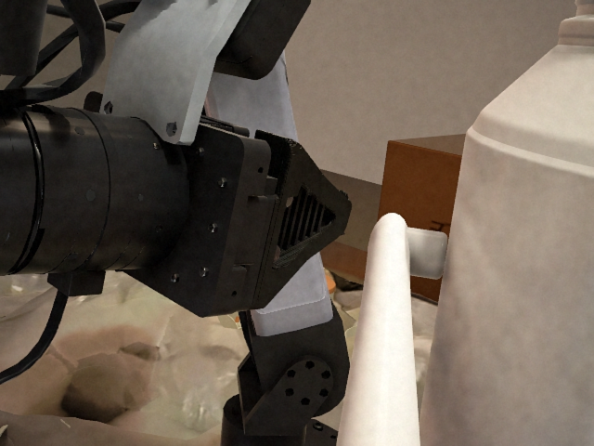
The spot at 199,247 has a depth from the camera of 24.7 cm.
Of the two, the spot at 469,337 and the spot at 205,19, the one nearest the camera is the spot at 469,337.
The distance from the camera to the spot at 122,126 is 24.3 cm.
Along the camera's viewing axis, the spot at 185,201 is 25.0 cm out.
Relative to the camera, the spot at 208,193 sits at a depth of 24.4 cm.
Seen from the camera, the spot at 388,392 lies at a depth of 15.4 cm.
